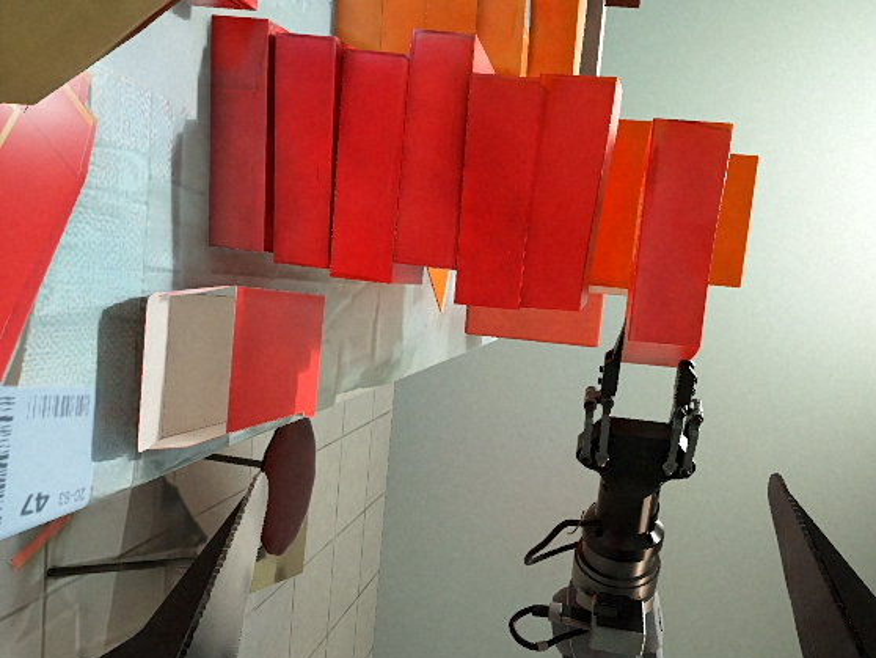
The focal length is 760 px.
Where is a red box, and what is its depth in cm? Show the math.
Location: (680, 275)
Endpoints: (654, 365), (692, 121)
Size in pixels = √((692 - 654)² + (365 - 121)²) = 247 px
True size ≈ 17.1 cm
Distance from the camera = focal length · true size / size in pixels = 760 · 17.1 / 247 = 52.6 cm
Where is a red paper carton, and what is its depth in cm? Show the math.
Location: (187, 368)
Endpoints: (225, 434), (236, 286)
Size in pixels = √((236 - 225)² + (434 - 286)²) = 148 px
True size ≈ 10.5 cm
Distance from the camera = focal length · true size / size in pixels = 760 · 10.5 / 148 = 53.9 cm
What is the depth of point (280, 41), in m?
0.507
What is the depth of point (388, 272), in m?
0.528
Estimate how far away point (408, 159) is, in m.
0.518
